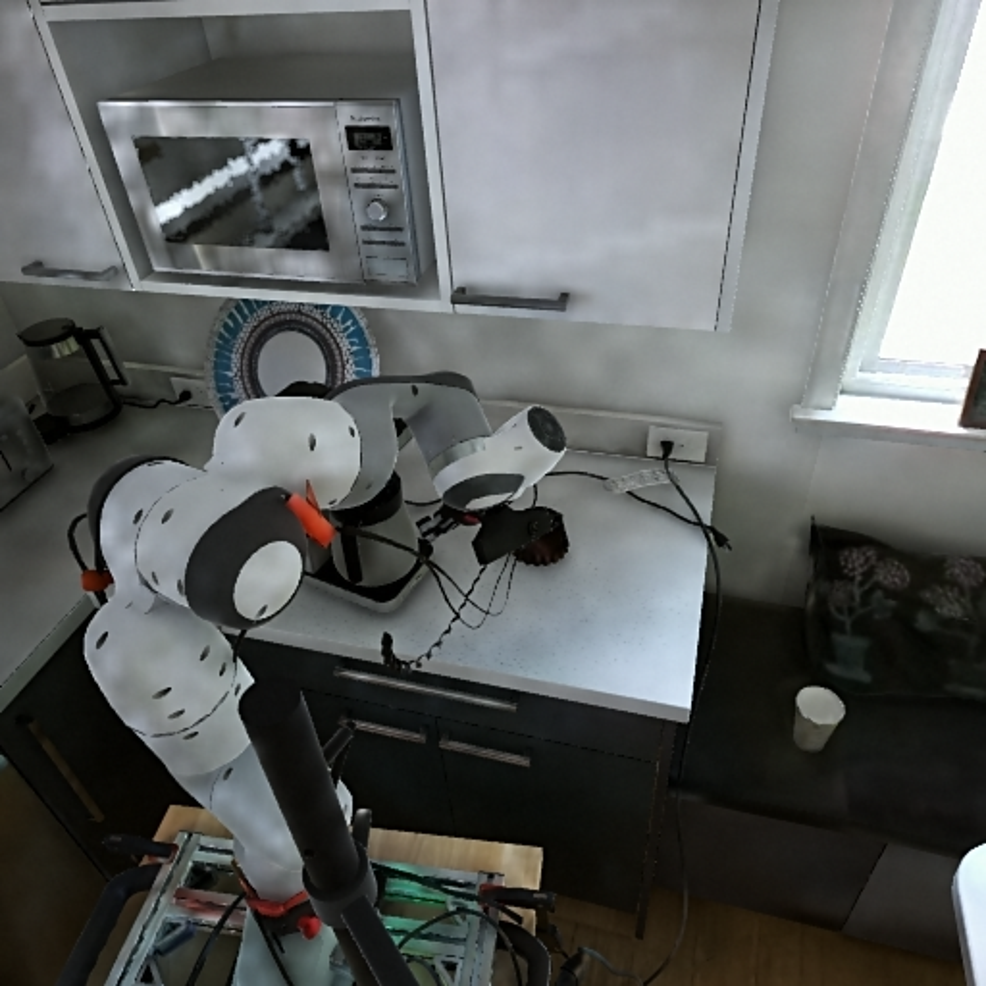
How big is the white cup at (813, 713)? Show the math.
Actual span ≈ 12.6 cm
Opposite edges: (795, 743), (829, 691)
Span in pixels = √((829 − 795)² + (743 − 691)²) = 62 px
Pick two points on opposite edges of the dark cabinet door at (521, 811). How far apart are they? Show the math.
Actual span ≈ 40.5 cm
Opposite edges: (450, 797), (646, 838)
Span in pixels = √((646 − 450)² + (838 − 797)²) = 200 px
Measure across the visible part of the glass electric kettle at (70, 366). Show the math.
Actual span ≈ 27.4 cm
Opposite edges: (53, 318), (92, 429)
Span in pixels = √((92 − 53)² + (429 − 318)²) = 118 px
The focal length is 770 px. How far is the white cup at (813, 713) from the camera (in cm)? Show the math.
Depth = focal length × actual span ÷ span in pixels = 770 × 12.6 ÷ 62 = 156.5 cm
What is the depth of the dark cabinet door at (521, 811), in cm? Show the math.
Depth = focal length × actual span ÷ span in pixels = 770 × 40.5 ÷ 200 = 155.9 cm
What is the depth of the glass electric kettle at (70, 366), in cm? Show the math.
Depth = focal length × actual span ÷ span in pixels = 770 × 27.4 ÷ 118 = 178.8 cm
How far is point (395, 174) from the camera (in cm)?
109.2
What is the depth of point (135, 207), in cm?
124.0
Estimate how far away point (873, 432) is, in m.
1.521
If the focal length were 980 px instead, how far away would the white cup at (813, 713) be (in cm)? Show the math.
Depth = focal length × actual span ÷ span in pixels = 980 × 12.6 ÷ 62 = 199.2 cm
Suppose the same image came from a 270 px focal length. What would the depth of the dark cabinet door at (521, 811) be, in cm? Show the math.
Depth = focal length × actual span ÷ span in pixels = 270 × 40.5 ÷ 200 = 54.7 cm
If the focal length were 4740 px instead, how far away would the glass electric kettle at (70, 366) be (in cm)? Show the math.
Depth = focal length × actual span ÷ span in pixels = 4740 × 27.4 ÷ 118 = 1100.6 cm
